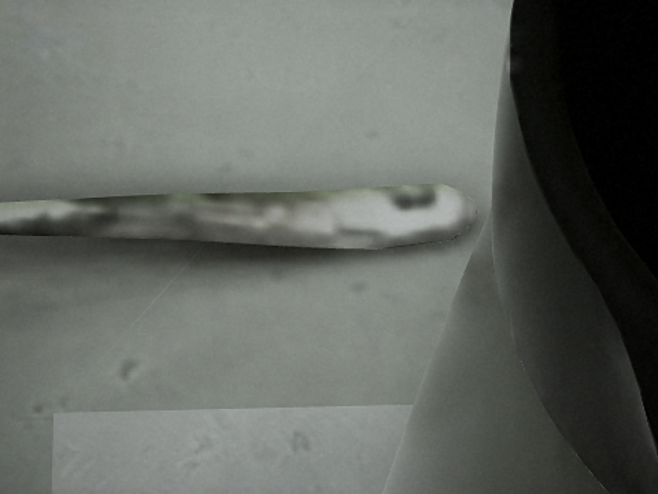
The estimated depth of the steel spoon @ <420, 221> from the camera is 48.5 centimetres.
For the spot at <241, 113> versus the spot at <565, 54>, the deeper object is the spot at <241, 113>.
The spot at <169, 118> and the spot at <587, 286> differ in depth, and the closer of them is the spot at <587, 286>.
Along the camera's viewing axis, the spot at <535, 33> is 28.1 centimetres out.
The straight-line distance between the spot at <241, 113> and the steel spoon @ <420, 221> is 4.9 centimetres.
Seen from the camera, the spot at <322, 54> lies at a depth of 51.7 centimetres.
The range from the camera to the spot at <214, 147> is 49.9 centimetres.
